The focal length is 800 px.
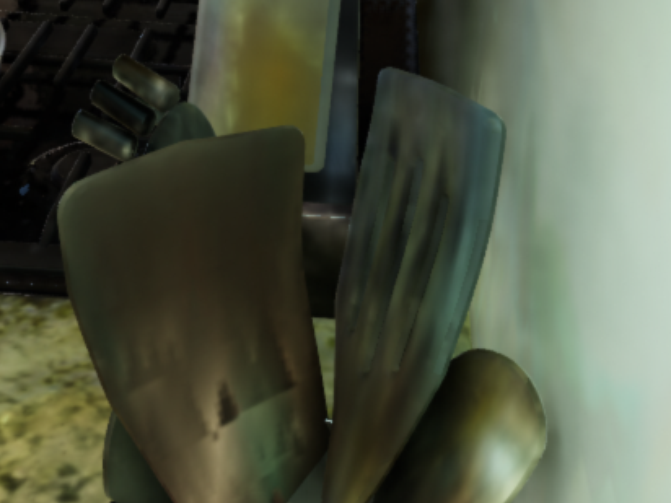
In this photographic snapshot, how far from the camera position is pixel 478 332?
16.57 inches

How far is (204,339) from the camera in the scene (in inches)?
9.58

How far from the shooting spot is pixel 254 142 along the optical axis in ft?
0.717

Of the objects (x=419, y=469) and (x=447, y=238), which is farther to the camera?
(x=419, y=469)

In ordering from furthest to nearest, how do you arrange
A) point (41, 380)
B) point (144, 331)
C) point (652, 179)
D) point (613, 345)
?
point (41, 380), point (144, 331), point (613, 345), point (652, 179)

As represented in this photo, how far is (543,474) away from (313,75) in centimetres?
25.5

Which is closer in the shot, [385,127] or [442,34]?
[385,127]

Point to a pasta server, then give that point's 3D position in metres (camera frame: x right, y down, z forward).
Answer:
(131, 109), at (-0.061, -0.042, 0.241)

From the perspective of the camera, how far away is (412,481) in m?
0.268

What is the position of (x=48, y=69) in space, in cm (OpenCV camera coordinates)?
(-29.3, -18.7, 82.8)

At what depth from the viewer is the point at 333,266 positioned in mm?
536

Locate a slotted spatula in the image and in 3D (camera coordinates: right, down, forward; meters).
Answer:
(432, 168), at (0.029, -0.025, 0.238)

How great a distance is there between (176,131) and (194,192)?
0.158ft

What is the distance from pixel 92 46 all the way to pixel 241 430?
684 mm

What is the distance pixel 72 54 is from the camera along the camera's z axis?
2.546 feet

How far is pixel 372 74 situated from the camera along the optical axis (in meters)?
0.642

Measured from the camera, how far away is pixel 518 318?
0.324 m

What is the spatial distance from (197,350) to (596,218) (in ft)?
0.404

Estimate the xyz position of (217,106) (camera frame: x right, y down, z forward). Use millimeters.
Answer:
(-67, -83, 458)
